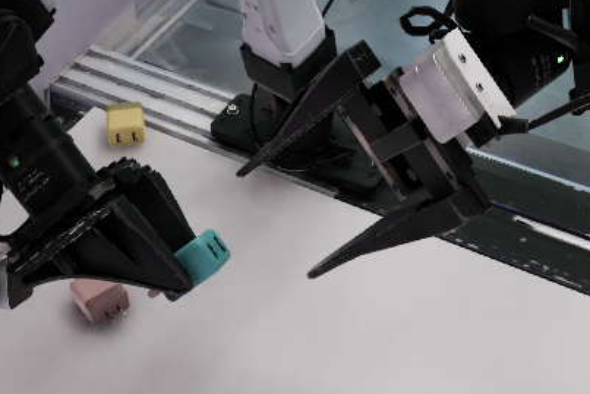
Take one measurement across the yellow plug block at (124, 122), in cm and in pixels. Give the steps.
Physical span ~ 5.0 cm
Endpoints: (123, 102), (127, 144)
Span in the image = sqrt((127 - 123)**2 + (144 - 102)**2) = 42 px
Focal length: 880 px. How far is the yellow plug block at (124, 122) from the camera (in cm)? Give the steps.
Distance = focal length * physical span / span in the image = 880 * 5.0 / 42 = 104.8 cm
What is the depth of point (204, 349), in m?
0.81
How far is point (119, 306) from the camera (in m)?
0.83
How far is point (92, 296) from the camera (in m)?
0.82
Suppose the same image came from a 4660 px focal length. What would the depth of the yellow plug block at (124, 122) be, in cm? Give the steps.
Distance = focal length * physical span / span in the image = 4660 * 5.0 / 42 = 554.8 cm
